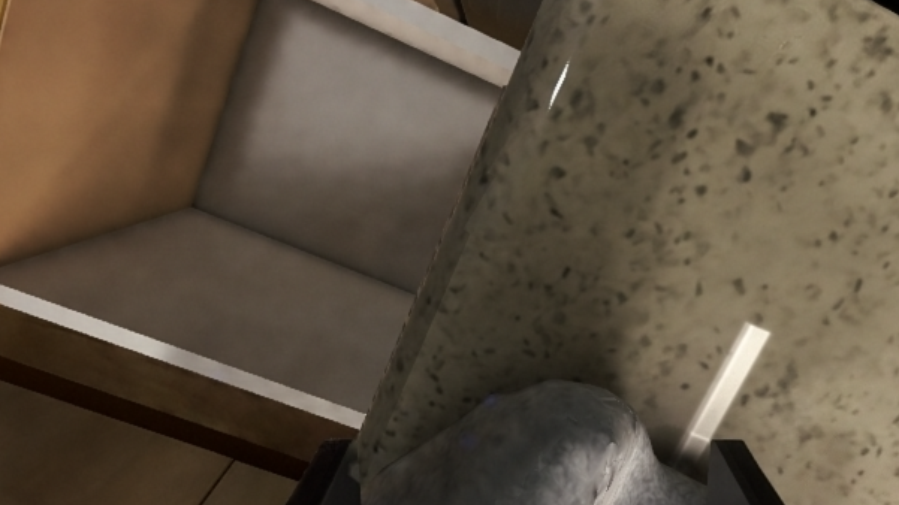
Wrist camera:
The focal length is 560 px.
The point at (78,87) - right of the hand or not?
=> No
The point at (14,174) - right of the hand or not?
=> No
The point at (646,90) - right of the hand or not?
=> Yes
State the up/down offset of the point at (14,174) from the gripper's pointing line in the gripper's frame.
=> Up: 52 mm
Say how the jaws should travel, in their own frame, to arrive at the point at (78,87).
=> Left: 283 mm, up: 104 mm, forward: 233 mm
